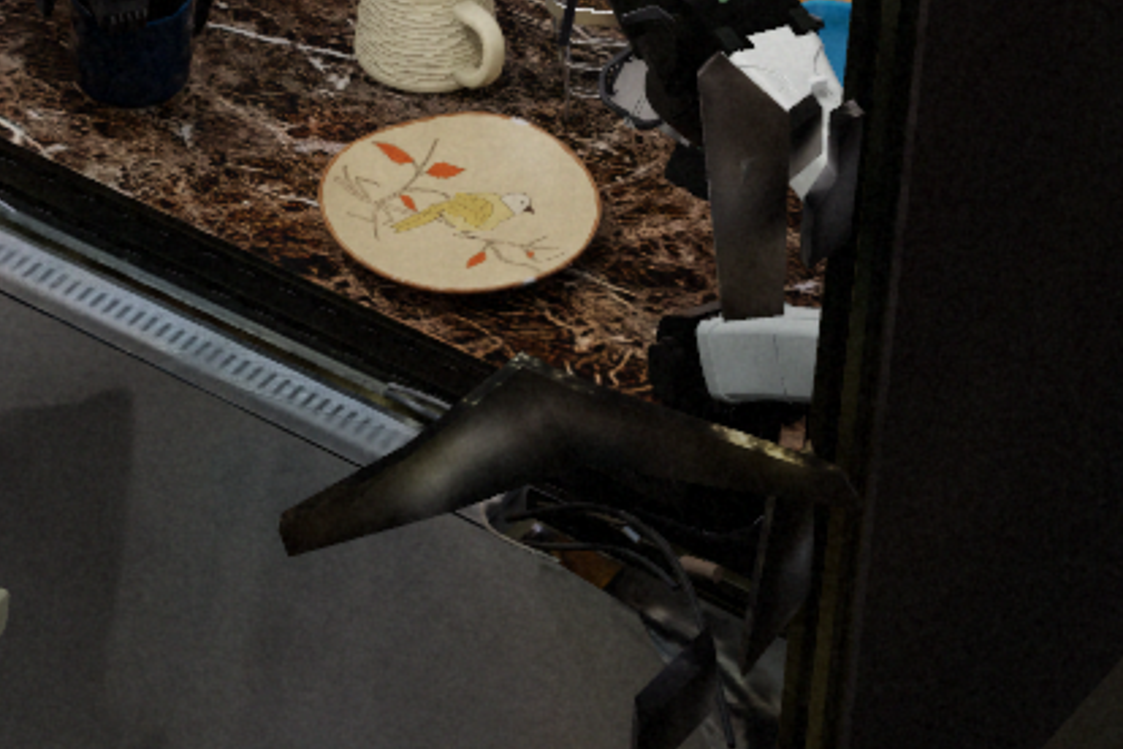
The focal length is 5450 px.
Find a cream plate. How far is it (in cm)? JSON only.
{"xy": [438, 191], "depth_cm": 379.2}
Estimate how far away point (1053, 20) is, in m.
3.03
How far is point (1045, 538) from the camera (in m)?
3.37
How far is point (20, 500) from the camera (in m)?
3.53
